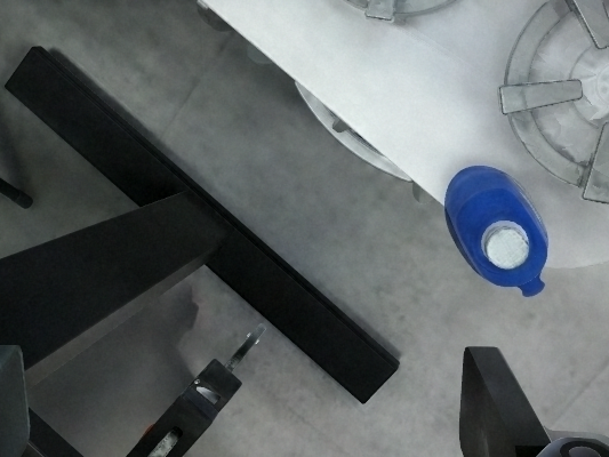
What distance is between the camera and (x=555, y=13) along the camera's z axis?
474 mm

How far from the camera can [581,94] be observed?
46.6 centimetres

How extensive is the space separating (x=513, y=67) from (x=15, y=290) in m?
0.356

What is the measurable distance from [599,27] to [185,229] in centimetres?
50.7

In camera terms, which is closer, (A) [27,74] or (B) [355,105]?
(B) [355,105]

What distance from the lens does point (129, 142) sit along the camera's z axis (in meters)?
0.969

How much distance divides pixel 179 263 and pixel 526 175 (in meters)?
0.377

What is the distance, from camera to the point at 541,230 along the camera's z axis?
0.417 m

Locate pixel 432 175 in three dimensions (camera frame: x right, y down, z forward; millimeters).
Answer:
(83, -34, 510)

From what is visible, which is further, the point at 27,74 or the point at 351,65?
the point at 27,74

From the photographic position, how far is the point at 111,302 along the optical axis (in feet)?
1.998

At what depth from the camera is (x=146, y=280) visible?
68.3cm

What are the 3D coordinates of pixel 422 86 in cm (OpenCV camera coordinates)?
(7.5, -9.1, 50.3)

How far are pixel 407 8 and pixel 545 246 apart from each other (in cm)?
17.5

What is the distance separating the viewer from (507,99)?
471 millimetres

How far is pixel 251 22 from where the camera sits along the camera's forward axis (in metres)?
0.515
